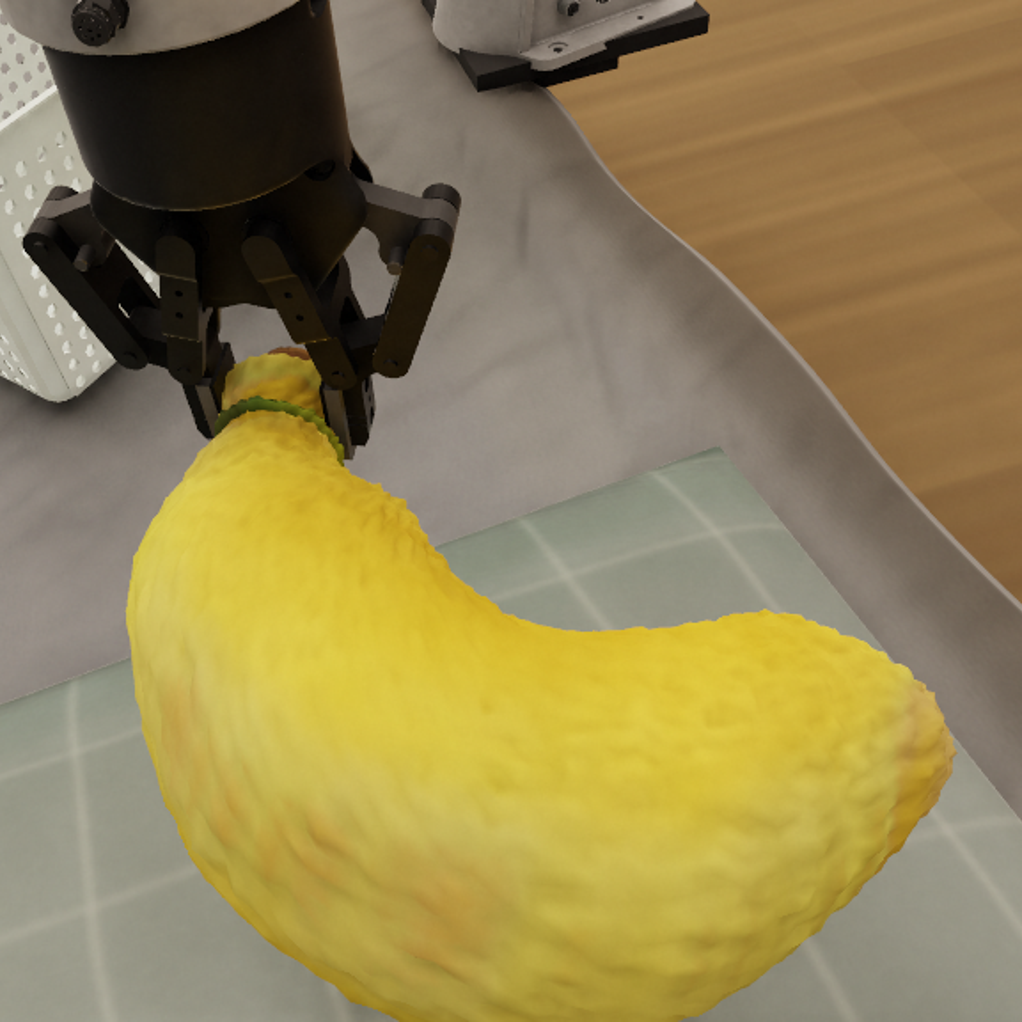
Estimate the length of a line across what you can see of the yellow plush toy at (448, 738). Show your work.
Physical size ≈ 20.3 cm
Edges: (131, 573), (817, 931)
Apparent size = √((817 − 131)² + (931 − 573)²) = 774 px
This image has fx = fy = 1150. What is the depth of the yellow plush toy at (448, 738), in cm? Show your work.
Distance from the camera = focal length × physical size / apparent size = 1150 × 20.3 / 774 = 30.2 cm
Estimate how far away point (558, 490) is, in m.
0.680
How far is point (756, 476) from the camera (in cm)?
66.6
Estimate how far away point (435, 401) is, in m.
0.740
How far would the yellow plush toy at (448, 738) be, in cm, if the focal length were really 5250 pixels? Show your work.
Distance from the camera = focal length × physical size / apparent size = 5250 × 20.3 / 774 = 137.7 cm
